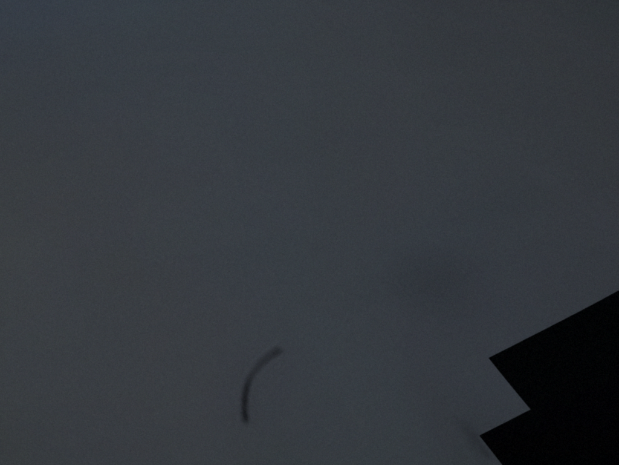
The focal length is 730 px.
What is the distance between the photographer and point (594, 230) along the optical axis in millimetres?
325

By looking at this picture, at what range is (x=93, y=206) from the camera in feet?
1.210

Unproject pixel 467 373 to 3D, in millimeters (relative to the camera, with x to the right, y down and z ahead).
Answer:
(60, 54, 279)

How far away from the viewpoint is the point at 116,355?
30.0 cm

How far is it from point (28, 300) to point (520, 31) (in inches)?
12.64

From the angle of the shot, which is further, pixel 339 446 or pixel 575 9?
pixel 575 9

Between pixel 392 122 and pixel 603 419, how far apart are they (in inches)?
7.67

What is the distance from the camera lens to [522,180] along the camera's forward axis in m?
0.353

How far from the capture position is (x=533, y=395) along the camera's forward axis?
0.269 meters

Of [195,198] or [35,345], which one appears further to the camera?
[195,198]

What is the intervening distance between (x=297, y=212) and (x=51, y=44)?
0.813ft

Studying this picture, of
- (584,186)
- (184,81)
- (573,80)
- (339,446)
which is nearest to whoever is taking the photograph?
(339,446)

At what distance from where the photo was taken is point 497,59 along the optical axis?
430mm

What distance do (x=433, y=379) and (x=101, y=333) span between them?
13.9 centimetres

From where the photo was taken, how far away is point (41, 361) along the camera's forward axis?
11.88 inches

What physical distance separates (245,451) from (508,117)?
0.228m

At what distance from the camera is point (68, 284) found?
1.087 ft

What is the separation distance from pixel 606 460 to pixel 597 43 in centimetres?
27.1

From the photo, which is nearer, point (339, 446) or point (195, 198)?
point (339, 446)

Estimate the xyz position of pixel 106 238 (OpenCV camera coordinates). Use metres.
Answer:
(-0.097, 0.003, 0.351)

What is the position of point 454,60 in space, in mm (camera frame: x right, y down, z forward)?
(86, -101, 433)

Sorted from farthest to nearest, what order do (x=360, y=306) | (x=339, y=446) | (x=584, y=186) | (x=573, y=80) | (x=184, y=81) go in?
(x=184, y=81) → (x=573, y=80) → (x=584, y=186) → (x=360, y=306) → (x=339, y=446)

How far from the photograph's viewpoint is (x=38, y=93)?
0.450m
